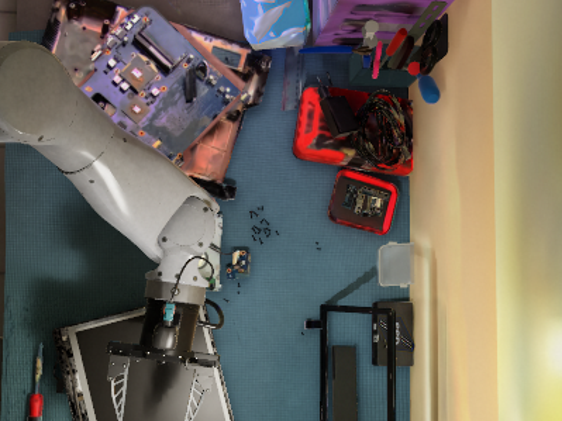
How far is the surface at (173, 127) from where the picture was taken? Round it. Don't use digits.
Answer: One hundred twenty-six centimetres
which of the black screen bezel at (390, 351) and the surface at (397, 341) does the camera see from farther away
Answer: The surface at (397, 341)
Could you estimate how far the laptop base shell at (216, 142) is from the camera? Round it. Don't use digits.
Answer: One hundred twenty-eight centimetres
Give me the range from the camera to the black power adapter at (341, 111). Round it. Don't use digits.
Answer: One hundred twenty-six centimetres
the depth at the motherboard at (166, 95)? Round it. Don't use digits.
Answer: One hundred twenty-six centimetres
Not the pixel distance, the real one: how far is the black screen bezel at (390, 351) from the laptop base shell at (216, 142)? Round it. Don't use digits.
Answer: Forty-two centimetres
What depth does the camera see the small clear plastic box at (390, 271) at? Round it. Don't use digits.
Answer: One hundred twenty-eight centimetres
So how far away from us is the surface at (300, 86) in this picture? Round it. Don't use digits.
Answer: One hundred thirty-one centimetres
